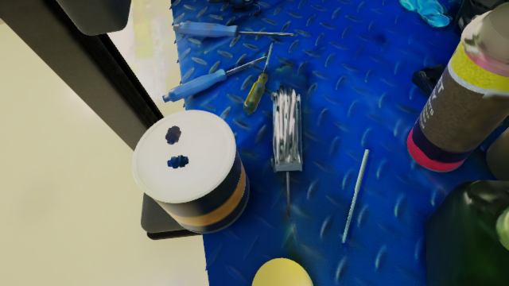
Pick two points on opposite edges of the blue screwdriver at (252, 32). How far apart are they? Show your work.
Real size ≈ 20.5 cm
Opposite edges: (173, 27), (297, 36)
Size in the image = √((297 - 173)² + (36 - 27)²) = 124 px
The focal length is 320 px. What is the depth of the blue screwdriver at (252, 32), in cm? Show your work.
Distance = focal length × real size / size in the image = 320 × 20.5 / 124 = 52.9 cm
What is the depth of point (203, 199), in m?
0.294
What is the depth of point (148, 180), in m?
0.301
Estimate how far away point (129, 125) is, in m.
0.906
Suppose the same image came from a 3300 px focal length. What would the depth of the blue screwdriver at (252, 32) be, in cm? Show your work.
Distance = focal length × real size / size in the image = 3300 × 20.5 / 124 = 545.6 cm
